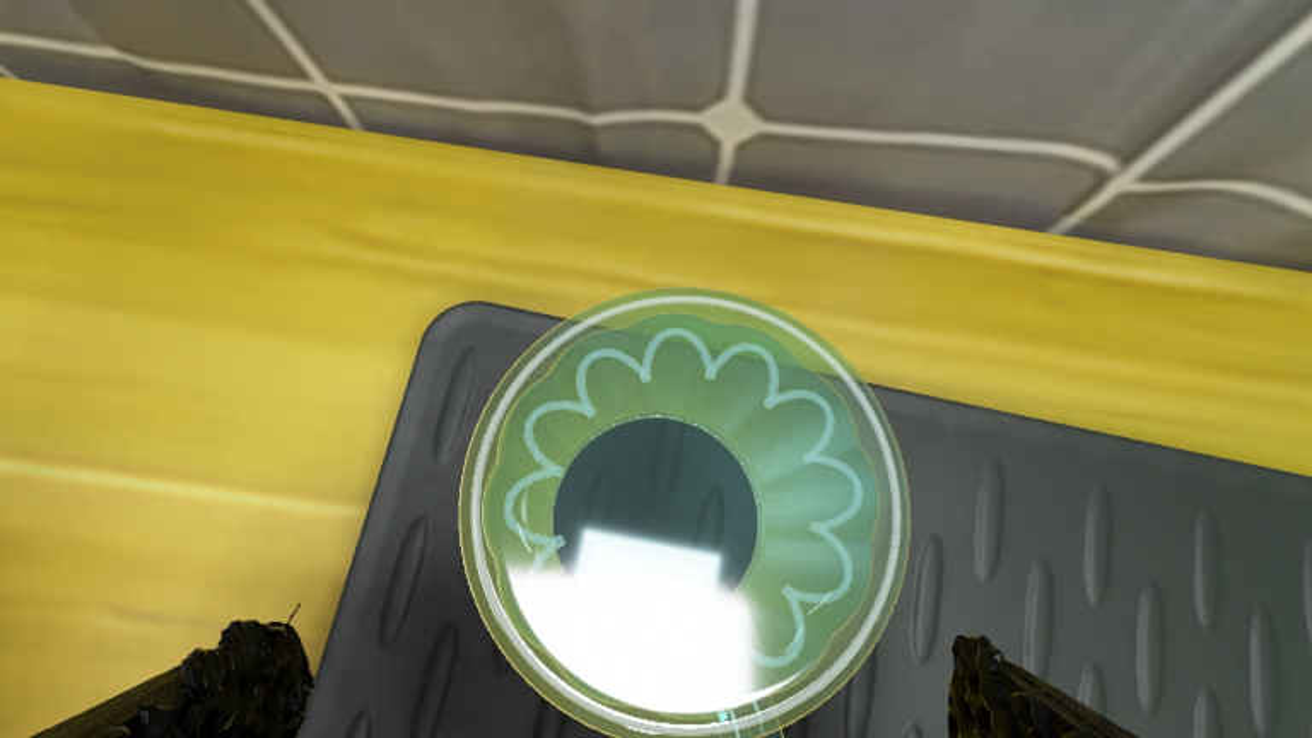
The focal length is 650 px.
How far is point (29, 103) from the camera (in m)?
0.27
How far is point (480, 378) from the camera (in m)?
0.24
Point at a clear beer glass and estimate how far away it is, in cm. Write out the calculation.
Position in the image: (709, 453)
Endpoints: (459, 512), (910, 512)
Size in the image = 910 - 459 = 451 px
Actual size ≈ 7.0 cm
Depth = focal length * actual size / size in the image = 650 * 7.0 / 451 = 10.1 cm
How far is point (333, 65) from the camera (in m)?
0.23
